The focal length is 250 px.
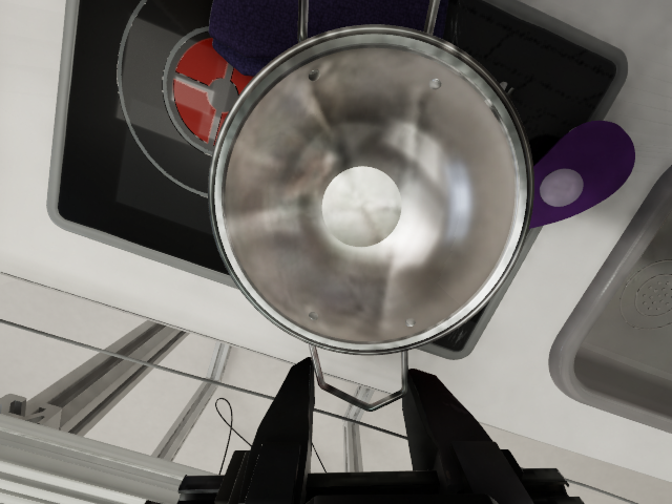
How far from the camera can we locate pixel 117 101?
0.430 ft

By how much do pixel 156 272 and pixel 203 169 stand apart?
7.3cm

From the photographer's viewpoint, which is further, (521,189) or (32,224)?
(32,224)

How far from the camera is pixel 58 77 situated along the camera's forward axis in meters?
0.13

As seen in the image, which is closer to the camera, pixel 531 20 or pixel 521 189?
pixel 521 189

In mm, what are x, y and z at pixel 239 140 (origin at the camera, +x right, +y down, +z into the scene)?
(-29, -33, 74)

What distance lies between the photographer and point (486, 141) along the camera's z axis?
7.8 cm

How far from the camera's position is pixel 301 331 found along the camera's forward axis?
86mm

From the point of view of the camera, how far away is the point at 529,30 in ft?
0.41

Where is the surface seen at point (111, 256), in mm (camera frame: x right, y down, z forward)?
(-140, 3, 155)

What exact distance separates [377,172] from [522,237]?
5.5cm

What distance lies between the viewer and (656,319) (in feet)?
0.73

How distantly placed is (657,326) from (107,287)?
44.4cm

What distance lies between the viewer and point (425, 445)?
0.233 feet

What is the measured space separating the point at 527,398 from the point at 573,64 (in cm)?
20.8

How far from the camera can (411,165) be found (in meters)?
0.10

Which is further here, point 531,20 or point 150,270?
point 150,270
